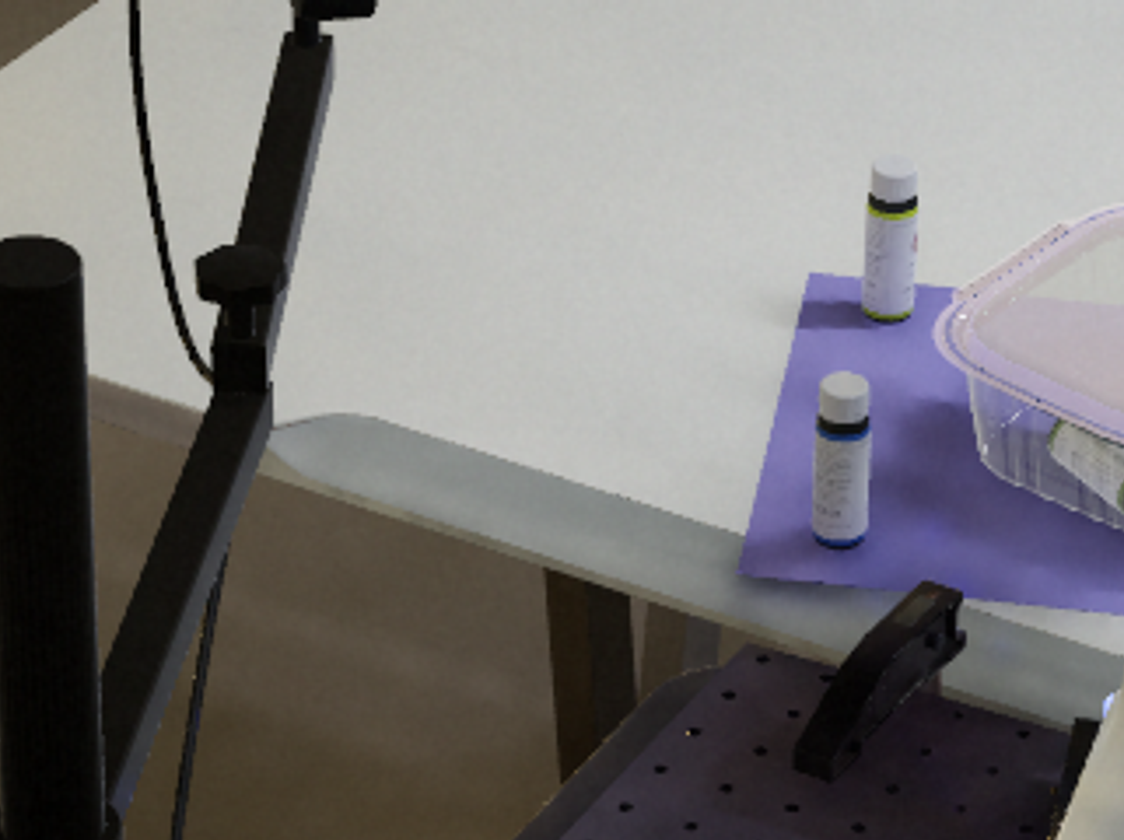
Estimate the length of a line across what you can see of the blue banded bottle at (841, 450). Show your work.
Physical span ~ 8.1 cm
Edge pixels: (837, 549), (845, 371)
Apparent span = sqrt((845 - 837)**2 + (549 - 371)**2) = 178 px
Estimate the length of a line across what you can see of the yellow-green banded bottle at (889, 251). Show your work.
Physical span ~ 8.2 cm
Edge pixels: (886, 324), (895, 154)
Apparent span = sqrt((895 - 886)**2 + (324 - 154)**2) = 170 px
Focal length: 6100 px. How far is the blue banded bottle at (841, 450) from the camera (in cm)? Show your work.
Distance = focal length * physical span / apparent span = 6100 * 8.1 / 178 = 277.6 cm
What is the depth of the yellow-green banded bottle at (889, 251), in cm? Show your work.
Distance = focal length * physical span / apparent span = 6100 * 8.2 / 170 = 294.2 cm
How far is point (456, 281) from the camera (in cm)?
282.8
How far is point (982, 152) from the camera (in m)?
2.958
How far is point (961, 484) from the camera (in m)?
2.703
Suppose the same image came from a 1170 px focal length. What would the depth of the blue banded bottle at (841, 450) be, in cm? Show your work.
Distance = focal length * physical span / apparent span = 1170 * 8.1 / 178 = 53.2 cm
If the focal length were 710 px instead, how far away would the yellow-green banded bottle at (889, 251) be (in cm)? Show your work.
Distance = focal length * physical span / apparent span = 710 * 8.2 / 170 = 34.2 cm
